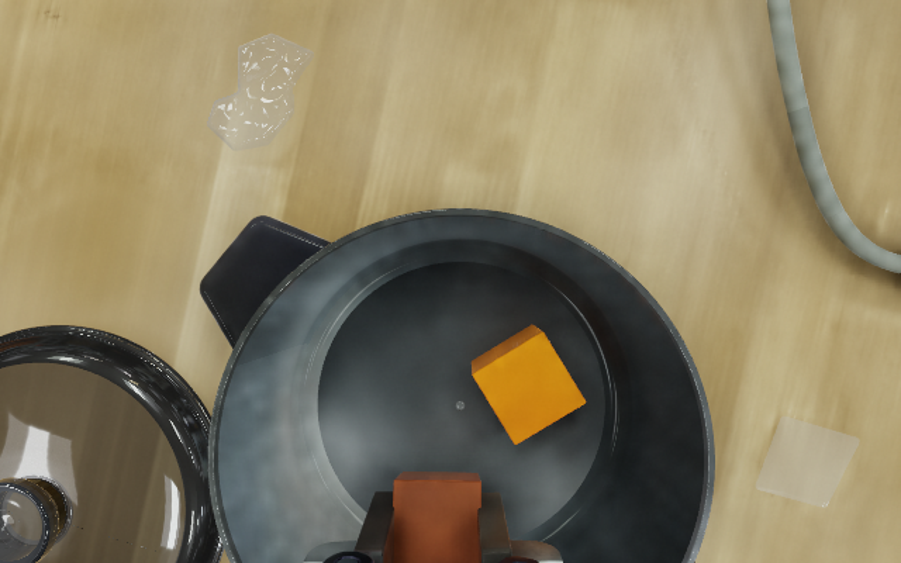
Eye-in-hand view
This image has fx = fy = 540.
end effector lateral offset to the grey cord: 14.5 cm right
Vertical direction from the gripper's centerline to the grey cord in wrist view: Up
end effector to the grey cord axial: 1.6 cm
